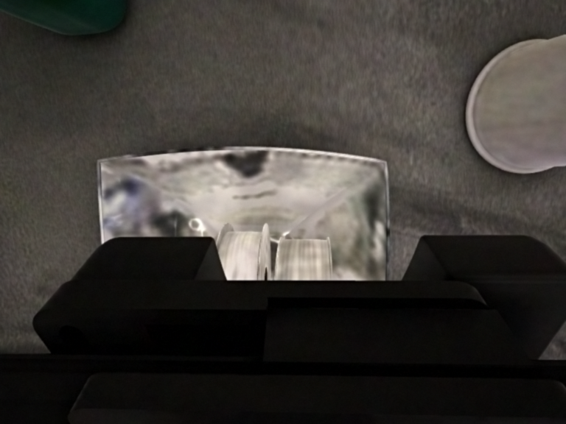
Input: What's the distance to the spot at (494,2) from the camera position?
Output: about 8.3 inches
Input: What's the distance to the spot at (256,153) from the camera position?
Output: about 7.5 inches
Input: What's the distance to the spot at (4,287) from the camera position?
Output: about 10.6 inches
